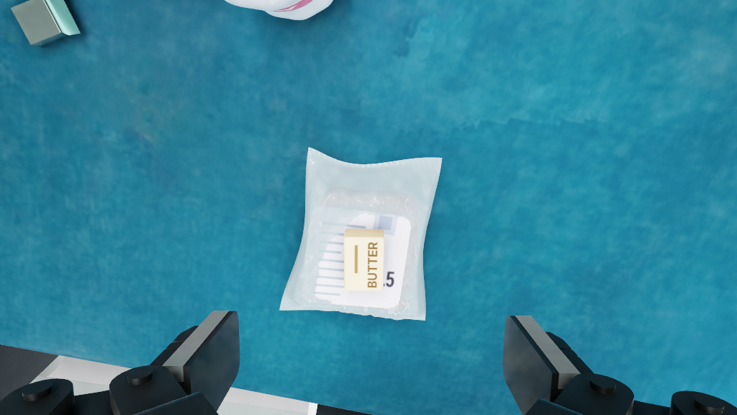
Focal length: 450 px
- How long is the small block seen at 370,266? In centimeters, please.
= 4
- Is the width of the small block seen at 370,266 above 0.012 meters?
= yes
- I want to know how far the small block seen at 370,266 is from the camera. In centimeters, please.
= 29
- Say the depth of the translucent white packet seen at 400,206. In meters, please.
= 0.29
